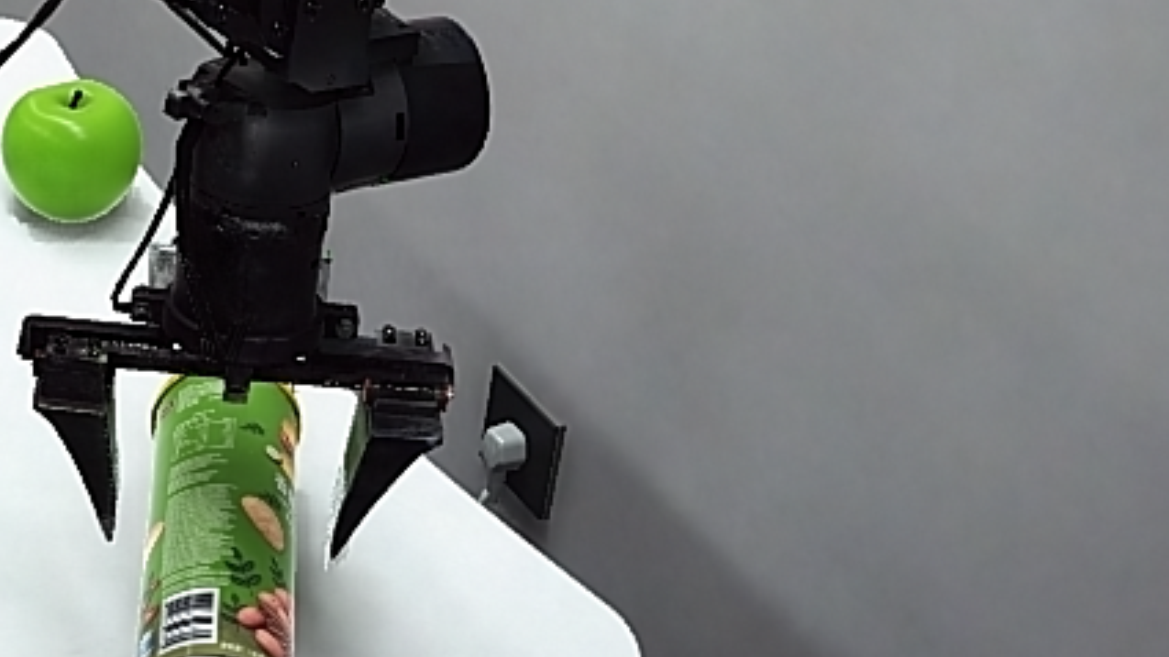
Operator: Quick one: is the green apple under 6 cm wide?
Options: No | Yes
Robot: No
